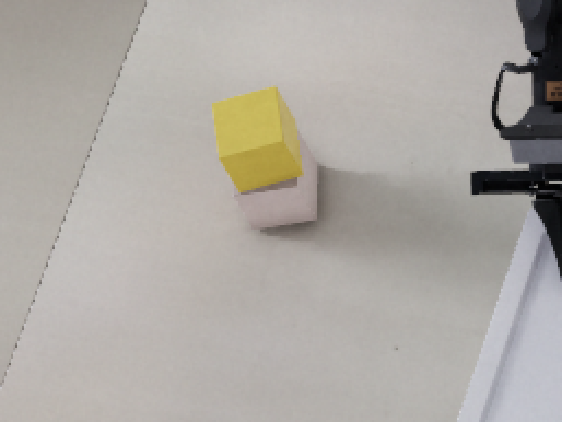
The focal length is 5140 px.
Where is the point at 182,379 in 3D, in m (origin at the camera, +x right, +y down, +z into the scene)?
(-0.086, 0.148, 4.529)

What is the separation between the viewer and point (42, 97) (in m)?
4.730

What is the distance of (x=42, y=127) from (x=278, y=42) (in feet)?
0.760

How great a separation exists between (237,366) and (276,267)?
101mm

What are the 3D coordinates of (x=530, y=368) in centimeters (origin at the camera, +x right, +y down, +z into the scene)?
(20.1, 12.7, 415.2)

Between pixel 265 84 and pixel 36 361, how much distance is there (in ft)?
1.086

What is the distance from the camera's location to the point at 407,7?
15.280 ft

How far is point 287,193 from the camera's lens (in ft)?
14.867

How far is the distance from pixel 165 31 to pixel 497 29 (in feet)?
1.051

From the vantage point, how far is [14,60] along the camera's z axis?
4.762m

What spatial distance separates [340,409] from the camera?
446.4cm

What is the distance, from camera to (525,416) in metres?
4.131

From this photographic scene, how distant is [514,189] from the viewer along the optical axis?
4187 millimetres

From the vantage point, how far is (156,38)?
4.725m
